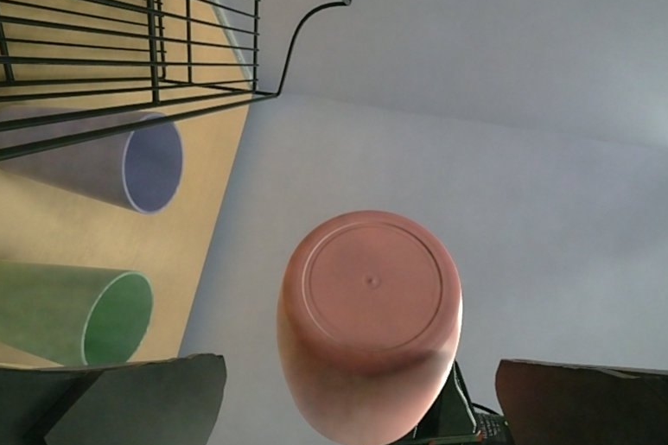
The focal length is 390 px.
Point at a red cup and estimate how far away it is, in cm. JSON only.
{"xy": [372, 373], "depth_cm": 10.3}
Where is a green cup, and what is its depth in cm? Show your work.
Location: (41, 311)
Edge pixels: (44, 358), (51, 263)
Size in the image = sqrt((51 - 44)^2 + (358 - 263)^2) = 95 px
Physical size: about 7.6 cm
Depth = focal length * physical size / size in the image = 390 * 7.6 / 95 = 31.2 cm
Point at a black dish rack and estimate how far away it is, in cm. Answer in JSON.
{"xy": [24, 148], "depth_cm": 17.0}
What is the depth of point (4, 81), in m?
0.308
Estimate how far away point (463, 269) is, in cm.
78.5
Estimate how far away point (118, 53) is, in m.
0.442
